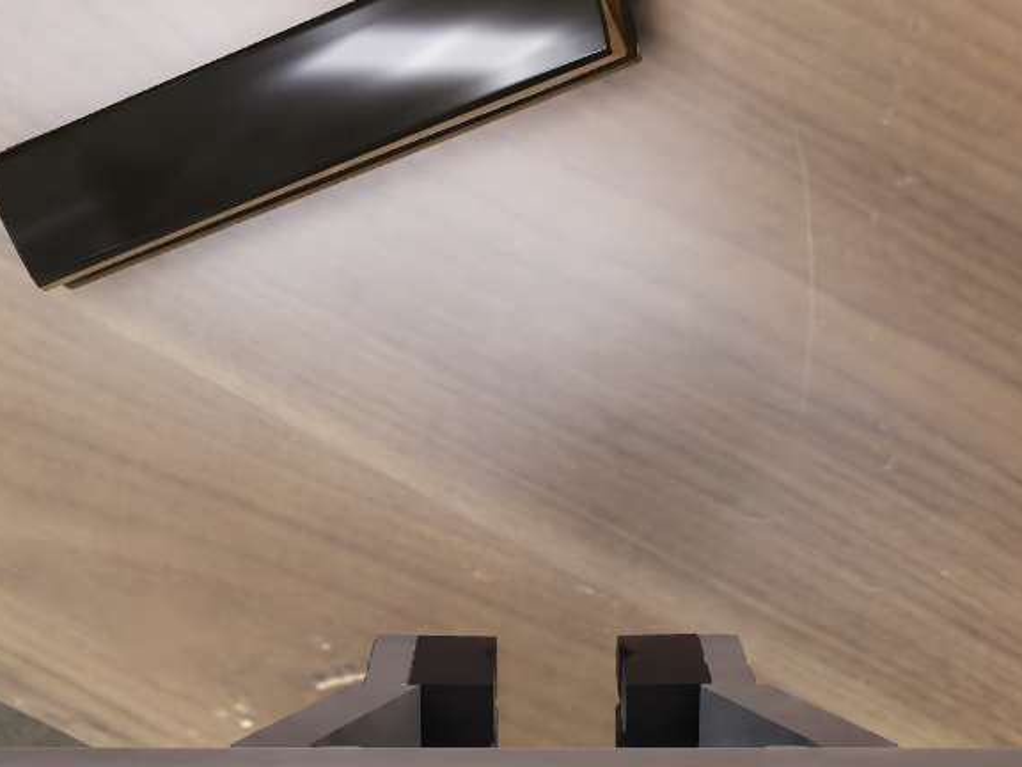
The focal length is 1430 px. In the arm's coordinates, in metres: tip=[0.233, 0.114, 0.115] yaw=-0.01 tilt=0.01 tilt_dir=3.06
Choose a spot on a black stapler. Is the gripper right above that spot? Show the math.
Black stapler: at (359, 121)
Going straight down, the gripper lands at: (548, 362)
Error right in the image: about -0.041 m
Error up in the image: about 0.063 m
Image right, in the arm's axes = (cos(yaw), sin(yaw)) = (cos(-0.01), sin(-0.01)) = (1.000, -0.010)
Image up, in the arm's axes = (-sin(yaw), cos(yaw)) = (0.010, 1.000)
Move = error right * image right + error up * image up = -0.041 * (1.000, -0.010) + 0.063 * (0.010, 1.000) = (-0.040, 0.063) m
Target = tip + move = (0.233, 0.114) + (-0.040, 0.063) = (0.193, 0.177) m
Distance to move = sqrt((-0.040)^2 + 0.063^2) = 0.075 m
Lined up (within 0.02 m)? 0.075 >= 0.02, so no
